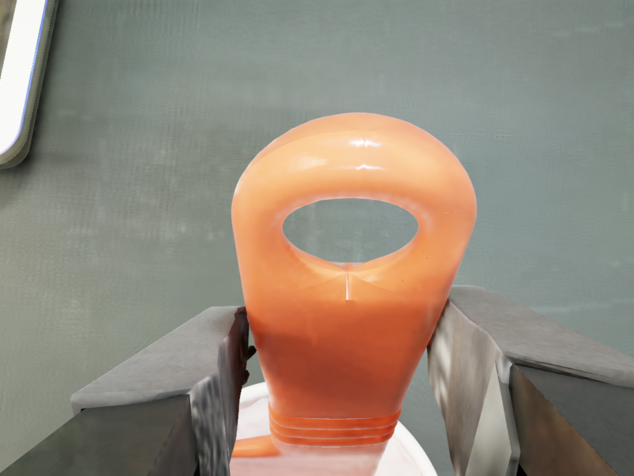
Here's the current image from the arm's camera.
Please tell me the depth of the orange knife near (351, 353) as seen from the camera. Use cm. 10cm
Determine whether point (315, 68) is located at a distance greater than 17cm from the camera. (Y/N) Y
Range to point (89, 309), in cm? 36cm
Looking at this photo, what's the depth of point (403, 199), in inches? 3in
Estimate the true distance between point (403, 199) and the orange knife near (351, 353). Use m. 0.03m
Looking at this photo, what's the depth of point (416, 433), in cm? 35cm
